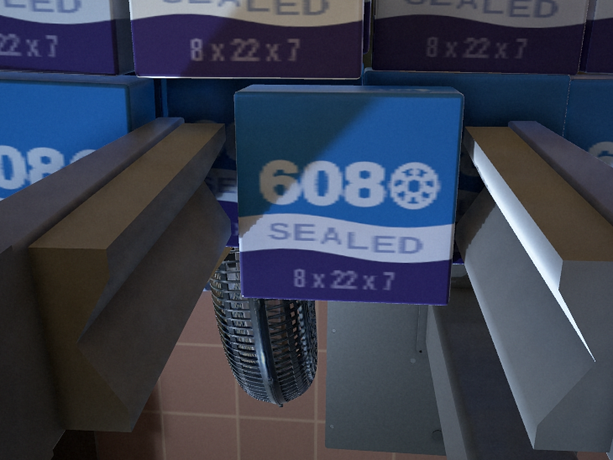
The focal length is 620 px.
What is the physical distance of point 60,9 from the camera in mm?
96

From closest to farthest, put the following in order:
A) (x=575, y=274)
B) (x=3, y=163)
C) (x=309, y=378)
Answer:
1. (x=575, y=274)
2. (x=3, y=163)
3. (x=309, y=378)

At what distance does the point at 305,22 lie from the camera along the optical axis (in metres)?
0.094

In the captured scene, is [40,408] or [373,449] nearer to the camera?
[40,408]

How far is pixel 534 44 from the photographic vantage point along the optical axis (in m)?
0.105

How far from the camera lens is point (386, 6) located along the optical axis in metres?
0.106

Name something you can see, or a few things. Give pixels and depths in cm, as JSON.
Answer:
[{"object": "blue box", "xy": [374, 193], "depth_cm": 10.1}]

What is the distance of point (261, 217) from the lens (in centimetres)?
10.4

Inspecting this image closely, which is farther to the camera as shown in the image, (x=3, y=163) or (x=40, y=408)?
(x=3, y=163)

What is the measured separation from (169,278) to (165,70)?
34mm

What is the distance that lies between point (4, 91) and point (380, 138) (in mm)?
61

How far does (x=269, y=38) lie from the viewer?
0.095 metres

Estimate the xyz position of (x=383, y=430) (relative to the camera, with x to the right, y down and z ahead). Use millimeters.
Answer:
(175, 457, 1419)

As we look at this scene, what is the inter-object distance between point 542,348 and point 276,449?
2.026 metres

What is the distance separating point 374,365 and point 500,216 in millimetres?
1316

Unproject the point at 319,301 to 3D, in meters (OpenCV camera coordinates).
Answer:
(0.038, 0.208, 1.804)

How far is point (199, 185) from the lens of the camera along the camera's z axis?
0.109 meters

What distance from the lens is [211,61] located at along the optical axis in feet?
0.318
